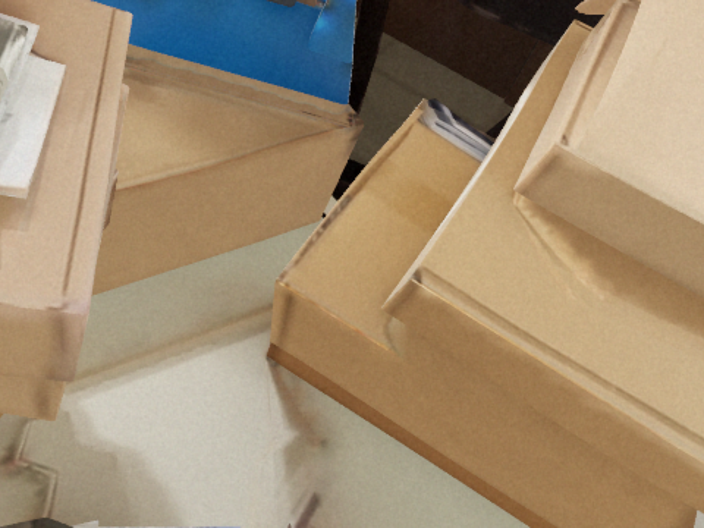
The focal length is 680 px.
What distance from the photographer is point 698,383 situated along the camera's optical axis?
0.44 metres

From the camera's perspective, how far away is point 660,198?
0.45 metres

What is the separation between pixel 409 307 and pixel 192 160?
0.901ft

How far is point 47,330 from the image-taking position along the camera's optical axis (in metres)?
0.28

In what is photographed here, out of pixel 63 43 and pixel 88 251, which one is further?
pixel 63 43

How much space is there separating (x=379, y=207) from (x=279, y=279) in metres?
0.11

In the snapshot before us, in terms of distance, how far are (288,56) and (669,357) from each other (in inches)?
17.54

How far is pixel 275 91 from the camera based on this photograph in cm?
70.6

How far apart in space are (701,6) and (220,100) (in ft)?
1.39

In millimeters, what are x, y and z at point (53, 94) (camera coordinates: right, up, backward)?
(-149, 84, -332)

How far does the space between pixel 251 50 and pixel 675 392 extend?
487mm

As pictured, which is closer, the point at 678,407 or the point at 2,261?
the point at 2,261

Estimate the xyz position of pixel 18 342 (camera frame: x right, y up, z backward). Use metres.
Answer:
(-0.143, -0.034, -0.286)

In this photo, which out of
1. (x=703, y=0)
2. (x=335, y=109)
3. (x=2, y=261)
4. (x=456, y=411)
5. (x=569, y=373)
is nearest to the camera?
(x=2, y=261)

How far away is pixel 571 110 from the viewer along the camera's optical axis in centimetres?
47.2

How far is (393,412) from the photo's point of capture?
1.859 ft

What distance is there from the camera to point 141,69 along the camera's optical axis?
66.6 cm

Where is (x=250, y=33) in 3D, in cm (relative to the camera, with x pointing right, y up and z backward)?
(-10.0, 22.7, -66.6)

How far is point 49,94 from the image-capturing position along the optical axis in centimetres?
33.1

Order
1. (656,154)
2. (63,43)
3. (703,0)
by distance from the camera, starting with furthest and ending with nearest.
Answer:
1. (703,0)
2. (656,154)
3. (63,43)

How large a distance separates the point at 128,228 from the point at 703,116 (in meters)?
0.48

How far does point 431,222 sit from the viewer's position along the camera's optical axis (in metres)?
0.55

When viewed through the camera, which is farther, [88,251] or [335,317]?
[335,317]
